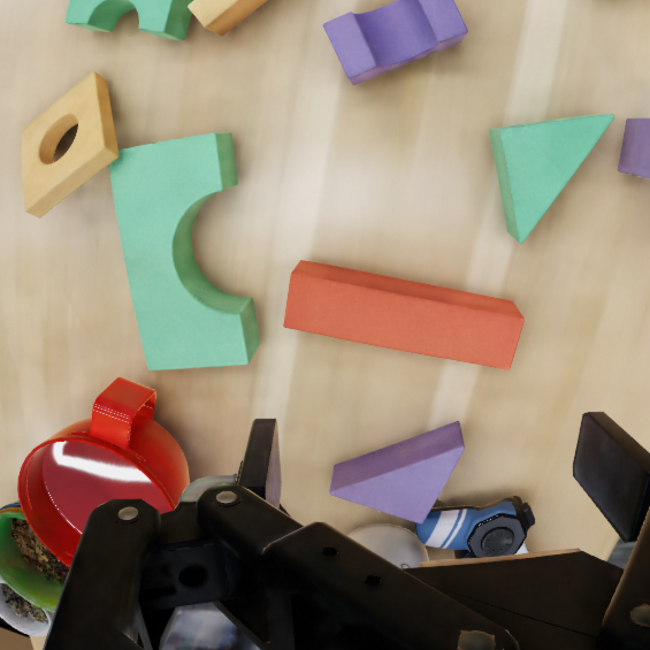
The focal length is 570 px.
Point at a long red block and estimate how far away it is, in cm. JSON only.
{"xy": [365, 298], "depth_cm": 34.6}
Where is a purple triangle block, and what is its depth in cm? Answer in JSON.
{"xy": [396, 468], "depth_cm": 39.4}
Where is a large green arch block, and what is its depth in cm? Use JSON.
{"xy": [176, 181], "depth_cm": 32.6}
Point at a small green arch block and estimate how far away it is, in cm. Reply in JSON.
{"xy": [99, 4], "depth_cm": 28.4}
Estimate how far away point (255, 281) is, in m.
0.387
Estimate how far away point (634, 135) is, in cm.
31.0
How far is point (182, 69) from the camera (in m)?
0.333
